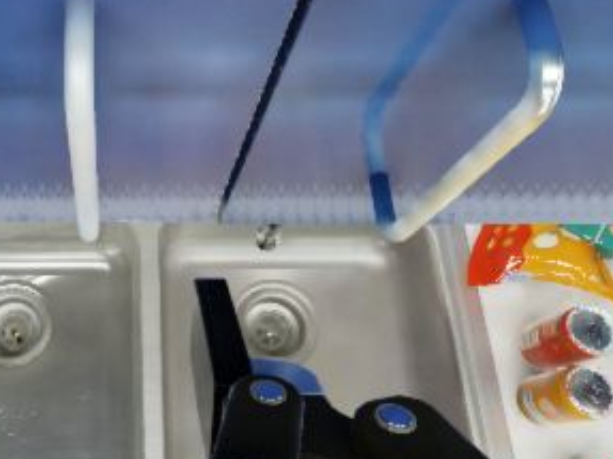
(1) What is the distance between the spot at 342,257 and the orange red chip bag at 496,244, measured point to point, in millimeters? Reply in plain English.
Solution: Measured point to point, the spot at 342,257 and the orange red chip bag at 496,244 are 204 millimetres apart.
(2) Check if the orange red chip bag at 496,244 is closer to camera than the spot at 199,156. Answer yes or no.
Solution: No.
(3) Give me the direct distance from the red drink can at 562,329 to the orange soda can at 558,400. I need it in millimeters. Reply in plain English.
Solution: A string stretched from the red drink can at 562,329 to the orange soda can at 558,400 would measure 77 millimetres.
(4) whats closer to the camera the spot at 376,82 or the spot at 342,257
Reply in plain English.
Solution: Looking at the spot at 376,82 and the spot at 342,257, what sits nearer the lens is the spot at 376,82.
